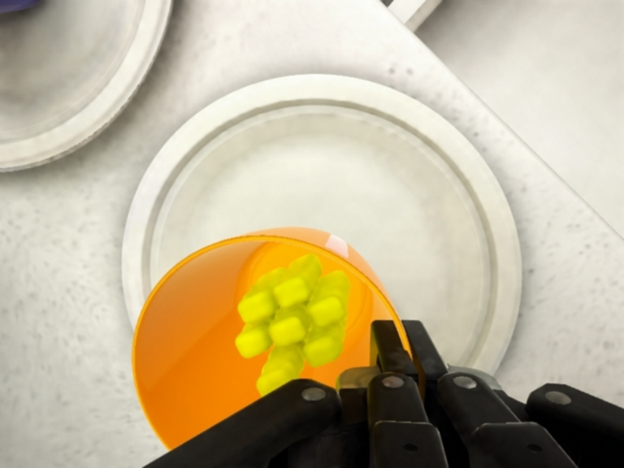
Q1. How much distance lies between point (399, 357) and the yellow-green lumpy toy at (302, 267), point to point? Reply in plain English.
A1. Straight-line distance, point (399, 357) to the yellow-green lumpy toy at (302, 267): 0.060 meters.

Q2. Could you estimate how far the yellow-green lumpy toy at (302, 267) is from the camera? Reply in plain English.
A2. The z-distance from the camera to the yellow-green lumpy toy at (302, 267) is 0.191 meters.

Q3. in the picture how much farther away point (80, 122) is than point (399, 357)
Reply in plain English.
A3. The distance from the camera to point (80, 122) minus the distance to point (399, 357) comes out to 0.088 meters.

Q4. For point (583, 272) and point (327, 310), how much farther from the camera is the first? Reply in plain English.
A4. The distance from the camera to point (583, 272) minus the distance to point (327, 310) comes out to 0.065 meters.

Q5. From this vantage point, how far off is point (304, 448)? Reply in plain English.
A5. The range from the camera to point (304, 448) is 0.114 meters.

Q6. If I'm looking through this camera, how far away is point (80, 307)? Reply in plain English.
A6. The z-distance from the camera to point (80, 307) is 0.278 meters.

